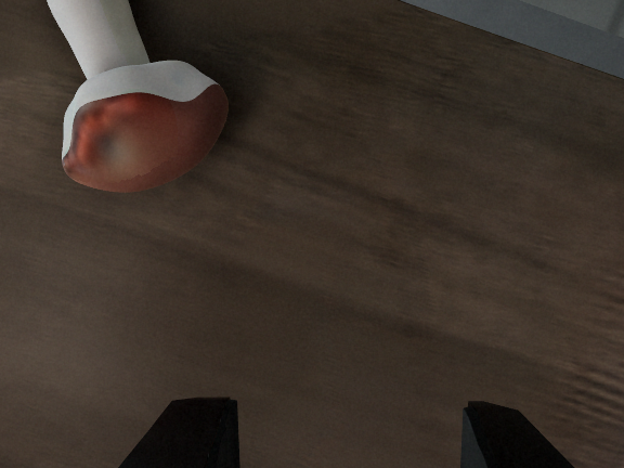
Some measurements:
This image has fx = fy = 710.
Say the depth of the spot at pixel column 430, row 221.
25.8 cm
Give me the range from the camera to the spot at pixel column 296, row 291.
26.8 cm
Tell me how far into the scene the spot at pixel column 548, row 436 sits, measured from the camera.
27.8 cm
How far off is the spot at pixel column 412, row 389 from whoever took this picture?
27.6 cm
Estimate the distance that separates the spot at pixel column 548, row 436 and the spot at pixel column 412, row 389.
5.8 cm
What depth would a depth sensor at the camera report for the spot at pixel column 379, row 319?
26.9 cm
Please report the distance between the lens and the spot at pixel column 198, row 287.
26.9 cm
